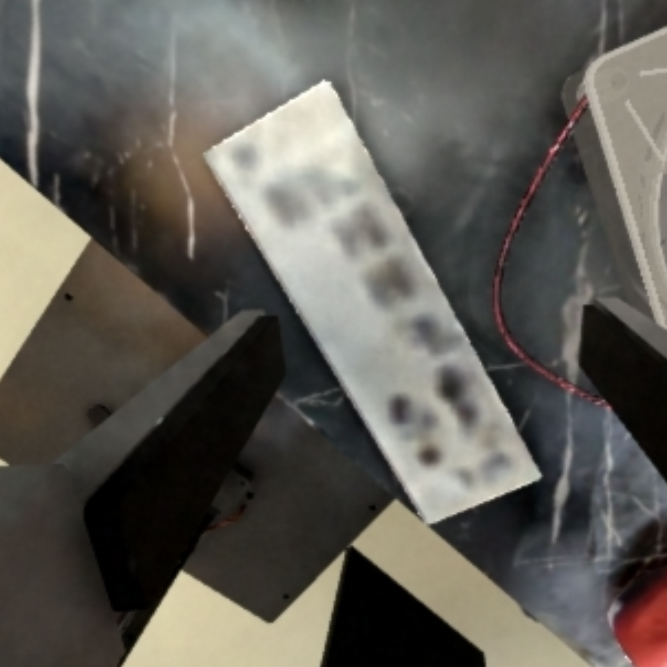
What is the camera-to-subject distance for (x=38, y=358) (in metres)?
0.663

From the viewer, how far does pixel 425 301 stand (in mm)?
150

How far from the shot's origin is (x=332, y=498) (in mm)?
652

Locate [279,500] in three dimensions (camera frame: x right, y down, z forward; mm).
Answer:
(-47, 212, 672)

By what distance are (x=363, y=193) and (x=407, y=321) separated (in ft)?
0.154

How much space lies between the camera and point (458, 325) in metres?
0.151

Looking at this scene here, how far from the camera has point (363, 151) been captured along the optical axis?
13.5 cm

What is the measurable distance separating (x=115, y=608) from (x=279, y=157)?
12.6cm

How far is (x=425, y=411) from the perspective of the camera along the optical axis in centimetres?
16.5

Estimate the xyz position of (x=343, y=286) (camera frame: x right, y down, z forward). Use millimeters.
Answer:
(9, -20, 154)

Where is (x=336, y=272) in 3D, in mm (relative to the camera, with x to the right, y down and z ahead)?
(6, -24, 153)

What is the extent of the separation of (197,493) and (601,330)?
0.061m

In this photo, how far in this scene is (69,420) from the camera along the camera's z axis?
69.1 cm

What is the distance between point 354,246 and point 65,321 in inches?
22.77

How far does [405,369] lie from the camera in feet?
0.526

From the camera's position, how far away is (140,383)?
645 millimetres
